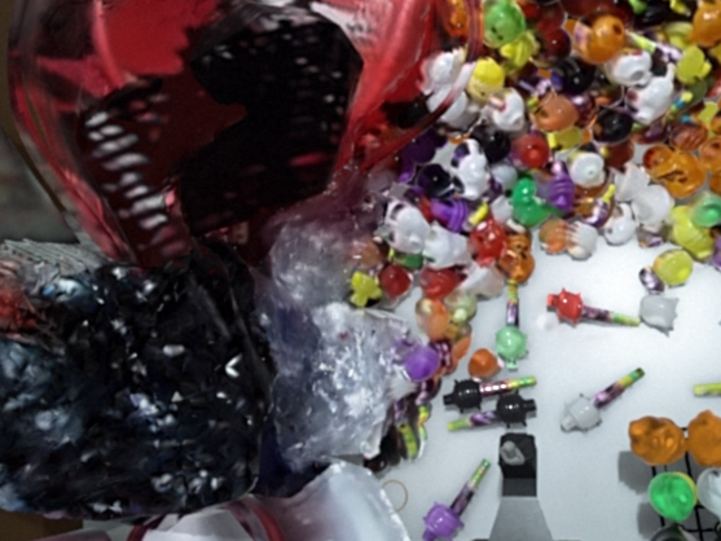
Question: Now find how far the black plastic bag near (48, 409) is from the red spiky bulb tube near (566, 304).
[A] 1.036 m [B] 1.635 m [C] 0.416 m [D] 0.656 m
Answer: C

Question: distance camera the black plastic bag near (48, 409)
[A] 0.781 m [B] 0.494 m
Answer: B

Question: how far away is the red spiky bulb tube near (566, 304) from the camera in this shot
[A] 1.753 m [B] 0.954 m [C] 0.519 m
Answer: C

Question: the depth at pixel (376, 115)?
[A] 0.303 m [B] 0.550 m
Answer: B

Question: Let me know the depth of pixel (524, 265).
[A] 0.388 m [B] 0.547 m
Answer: B

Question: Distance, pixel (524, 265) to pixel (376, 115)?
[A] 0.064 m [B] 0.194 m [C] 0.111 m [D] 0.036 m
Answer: B

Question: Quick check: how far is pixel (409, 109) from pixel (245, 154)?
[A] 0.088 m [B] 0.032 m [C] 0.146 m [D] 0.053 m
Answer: C

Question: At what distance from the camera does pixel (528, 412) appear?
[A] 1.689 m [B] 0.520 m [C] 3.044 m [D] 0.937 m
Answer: B

